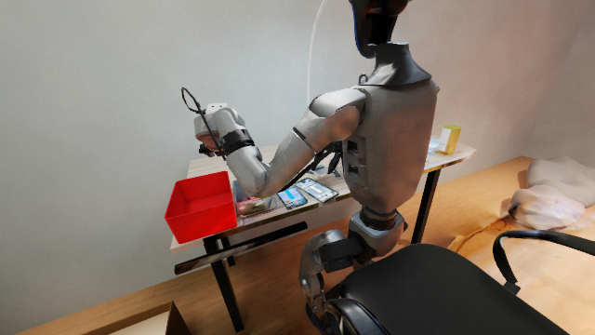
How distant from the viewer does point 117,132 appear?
0.869 metres

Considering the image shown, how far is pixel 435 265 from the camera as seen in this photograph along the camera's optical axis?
687 mm

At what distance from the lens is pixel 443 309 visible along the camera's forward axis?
563mm

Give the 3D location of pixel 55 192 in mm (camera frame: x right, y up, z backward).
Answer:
(-1063, -108, -865)

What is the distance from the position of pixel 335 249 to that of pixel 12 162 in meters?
1.277

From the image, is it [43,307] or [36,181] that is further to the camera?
[43,307]

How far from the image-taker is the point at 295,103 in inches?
44.22

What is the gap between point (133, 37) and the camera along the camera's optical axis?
77.6cm

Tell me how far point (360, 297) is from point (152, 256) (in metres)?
1.175

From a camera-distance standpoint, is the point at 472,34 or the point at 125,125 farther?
the point at 472,34

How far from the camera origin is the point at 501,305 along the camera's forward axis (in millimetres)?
562

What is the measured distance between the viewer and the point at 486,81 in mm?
1683

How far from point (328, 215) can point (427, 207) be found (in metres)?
0.672

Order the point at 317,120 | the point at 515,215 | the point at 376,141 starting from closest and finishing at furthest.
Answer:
the point at 317,120
the point at 376,141
the point at 515,215

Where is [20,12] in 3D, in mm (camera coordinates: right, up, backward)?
(-917, 513, -654)

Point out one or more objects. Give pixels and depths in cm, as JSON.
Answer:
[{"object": "white plastic bag", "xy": [551, 202], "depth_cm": 142.5}, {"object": "open smartphone", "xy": [287, 200], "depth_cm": 63.7}, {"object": "yellow canister", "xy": [451, 135], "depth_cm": 84.7}, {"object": "red basket", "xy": [188, 217], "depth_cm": 47.8}]

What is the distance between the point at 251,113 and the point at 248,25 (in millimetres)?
389

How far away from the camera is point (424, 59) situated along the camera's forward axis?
1347 mm
